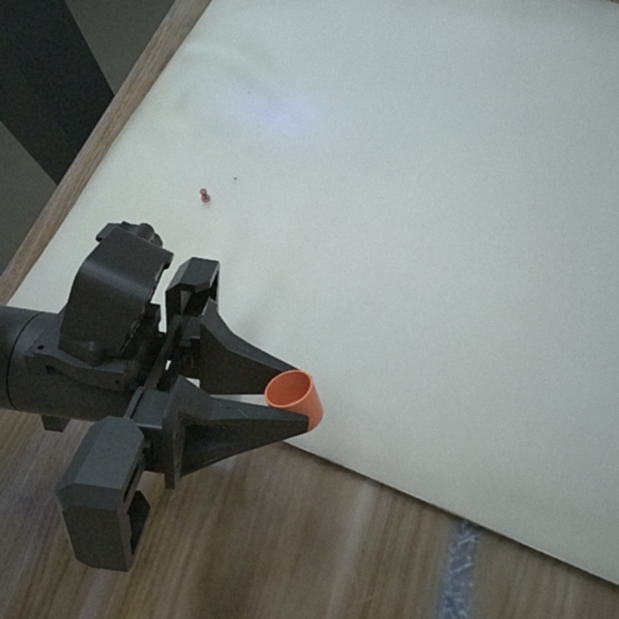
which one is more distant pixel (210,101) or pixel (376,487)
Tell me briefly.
Looks like pixel (210,101).
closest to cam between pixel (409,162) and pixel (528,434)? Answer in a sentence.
That would be pixel (528,434).
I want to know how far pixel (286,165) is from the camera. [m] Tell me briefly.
Somewhere near 0.475 meters.
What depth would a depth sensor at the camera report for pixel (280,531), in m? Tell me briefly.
Estimated at 0.367 meters.
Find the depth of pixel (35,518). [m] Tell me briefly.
Roughly 0.374 meters from the viewpoint.
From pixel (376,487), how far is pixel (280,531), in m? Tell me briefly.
Somewhere around 0.084 meters.
